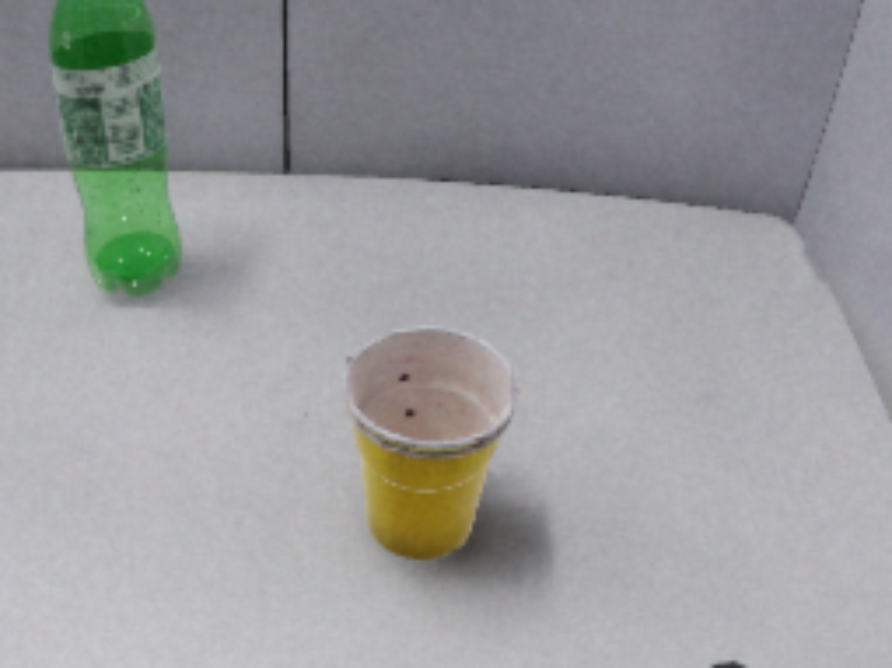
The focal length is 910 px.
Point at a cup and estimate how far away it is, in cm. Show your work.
Position in the image: (435, 389)
Opposite edges: (342, 388), (516, 388)
Size in the image = 516 - 342 = 174 px
True size ≈ 7.3 cm
Distance = focal length · true size / size in the image = 910 · 7.3 / 174 = 38.2 cm
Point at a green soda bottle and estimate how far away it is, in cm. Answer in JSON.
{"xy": [89, 36], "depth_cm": 42.7}
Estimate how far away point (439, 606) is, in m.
0.403
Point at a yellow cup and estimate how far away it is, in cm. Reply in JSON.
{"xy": [432, 491], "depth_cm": 37.7}
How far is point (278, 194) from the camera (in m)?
0.650
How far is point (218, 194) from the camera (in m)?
0.649
